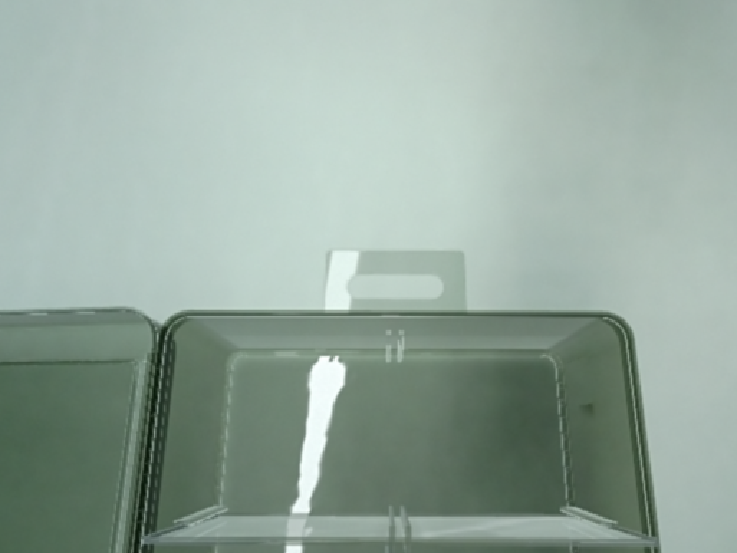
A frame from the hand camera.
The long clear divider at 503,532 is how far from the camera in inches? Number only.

4.4

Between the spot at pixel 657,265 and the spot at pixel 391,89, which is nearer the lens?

spot at pixel 657,265

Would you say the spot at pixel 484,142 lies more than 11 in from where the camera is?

no

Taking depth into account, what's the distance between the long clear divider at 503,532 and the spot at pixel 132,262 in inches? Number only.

5.7

